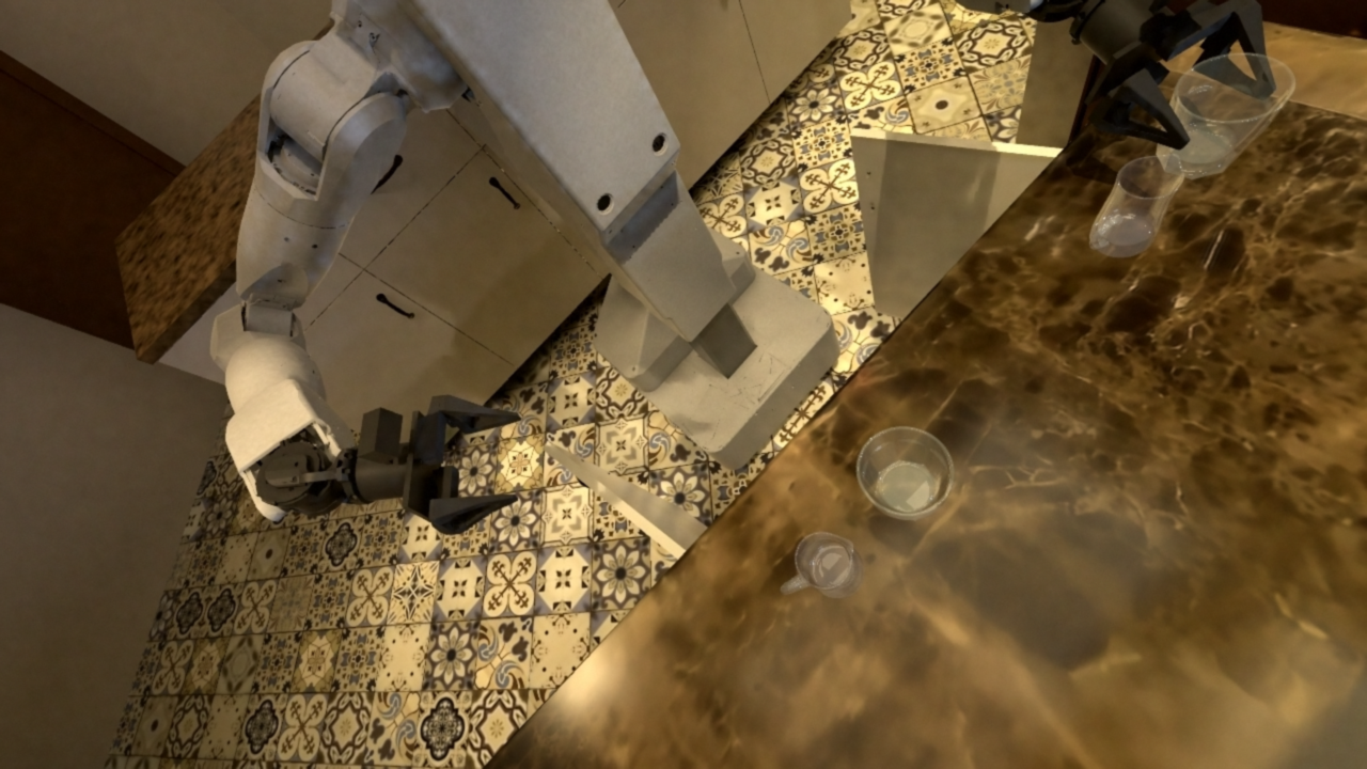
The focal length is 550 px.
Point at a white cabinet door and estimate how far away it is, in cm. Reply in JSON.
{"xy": [668, 523], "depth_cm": 102.7}
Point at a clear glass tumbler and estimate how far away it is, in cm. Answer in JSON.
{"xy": [1220, 134], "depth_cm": 48.4}
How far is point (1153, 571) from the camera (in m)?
0.457
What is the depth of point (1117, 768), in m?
0.421
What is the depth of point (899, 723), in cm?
48.2
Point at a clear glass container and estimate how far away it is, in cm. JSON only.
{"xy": [1163, 177], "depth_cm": 50.4}
